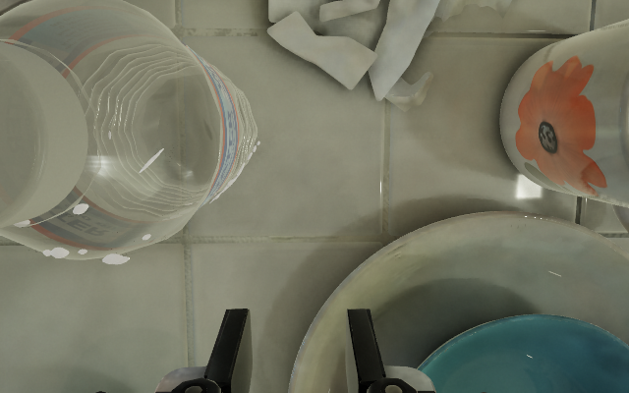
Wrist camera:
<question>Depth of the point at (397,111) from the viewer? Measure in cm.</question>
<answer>26.5 cm.</answer>
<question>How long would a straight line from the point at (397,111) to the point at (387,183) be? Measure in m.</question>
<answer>0.040 m.</answer>
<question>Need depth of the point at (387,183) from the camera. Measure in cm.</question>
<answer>27.0 cm.</answer>
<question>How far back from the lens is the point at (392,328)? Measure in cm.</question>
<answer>27.4 cm.</answer>
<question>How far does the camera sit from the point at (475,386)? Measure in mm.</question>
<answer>279 mm.</answer>
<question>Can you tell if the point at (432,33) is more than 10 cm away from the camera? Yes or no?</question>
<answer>Yes.</answer>
